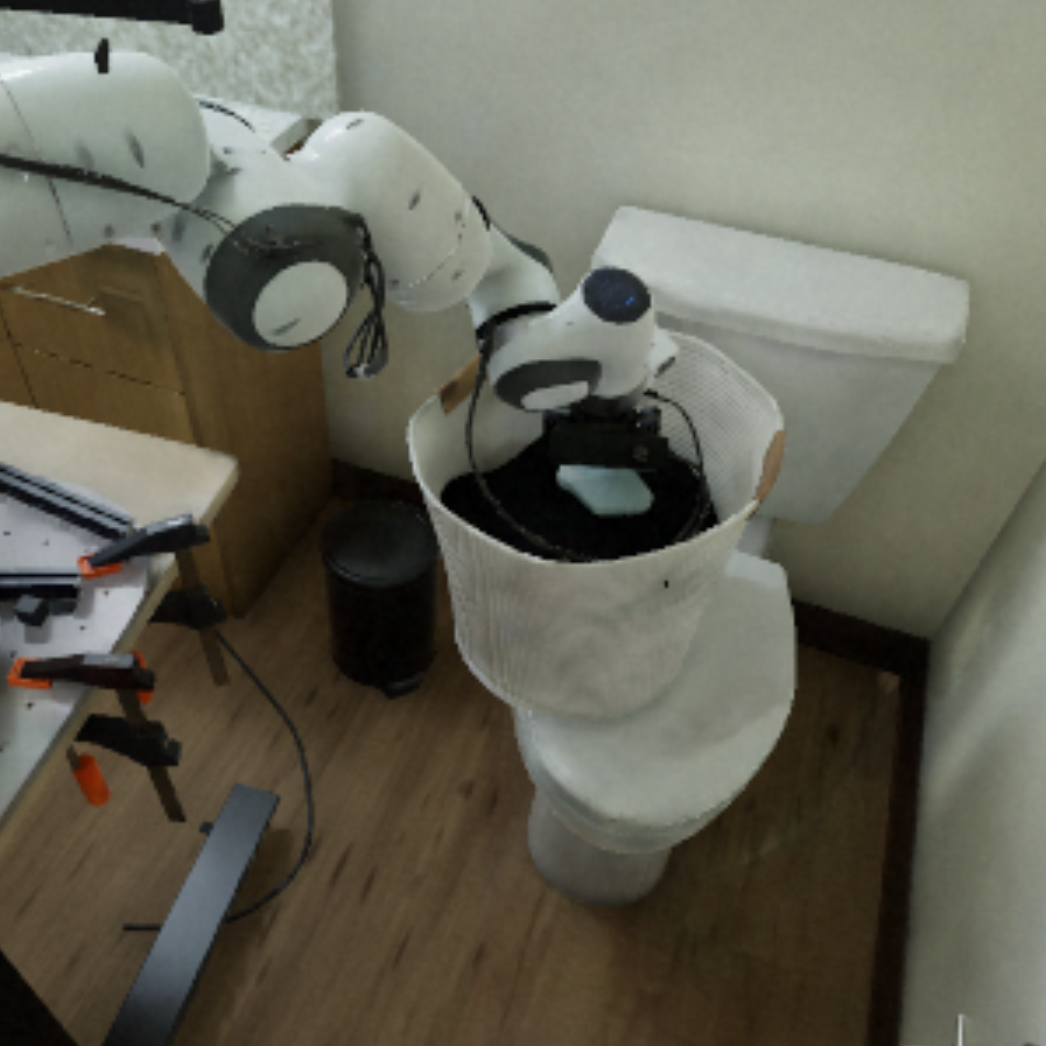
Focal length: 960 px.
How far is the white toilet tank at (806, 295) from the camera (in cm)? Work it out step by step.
Actual size ≈ 47.5 cm
Opposite edges: (598, 251), (964, 329)
Size in the image = √((964 - 598)² + (329 - 251)²) = 374 px
Distance from the camera = focal length × actual size / size in the image = 960 × 47.5 / 374 = 121.9 cm
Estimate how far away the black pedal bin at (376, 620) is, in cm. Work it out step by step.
Actual size ≈ 34.7 cm
Opposite edges: (379, 501), (379, 689)
Size in the image = 689 - 501 = 188 px
Distance from the camera = focal length × actual size / size in the image = 960 × 34.7 / 188 = 177.2 cm
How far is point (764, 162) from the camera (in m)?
1.291
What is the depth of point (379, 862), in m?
1.528
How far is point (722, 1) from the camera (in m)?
1.181
